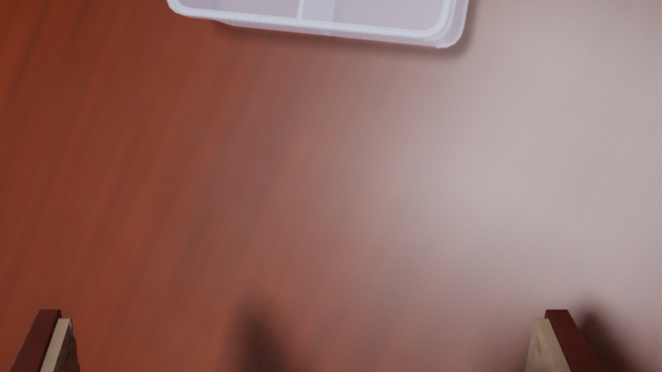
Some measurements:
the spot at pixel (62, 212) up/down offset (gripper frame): down 2.3 centimeters
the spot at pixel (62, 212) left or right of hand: left
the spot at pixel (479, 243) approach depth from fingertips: 5.1 centimeters
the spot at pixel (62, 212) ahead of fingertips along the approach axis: 9.1 centimeters
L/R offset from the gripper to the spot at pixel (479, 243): right 4.1 centimeters
